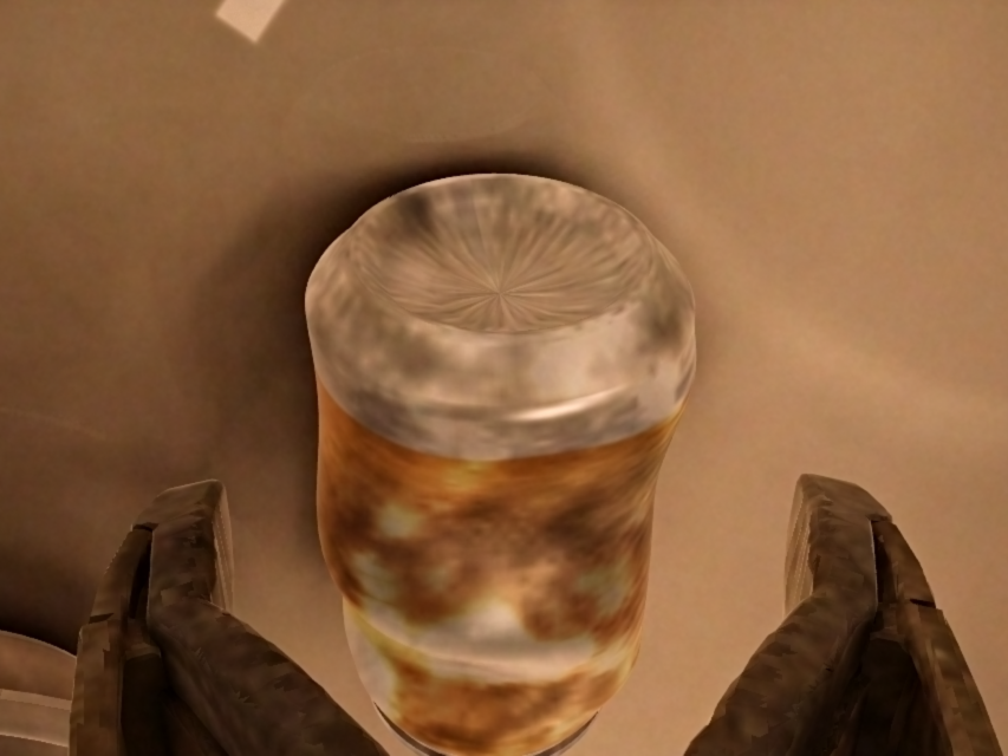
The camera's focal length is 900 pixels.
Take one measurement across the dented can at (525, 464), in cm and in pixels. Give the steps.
Actual span: about 5.6 cm
Opposite edges: (317, 464), (661, 464)
Span in pixels = 661 - 317 = 344 px
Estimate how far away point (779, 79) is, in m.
0.164
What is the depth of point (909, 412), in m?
0.234
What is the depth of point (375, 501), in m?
0.142
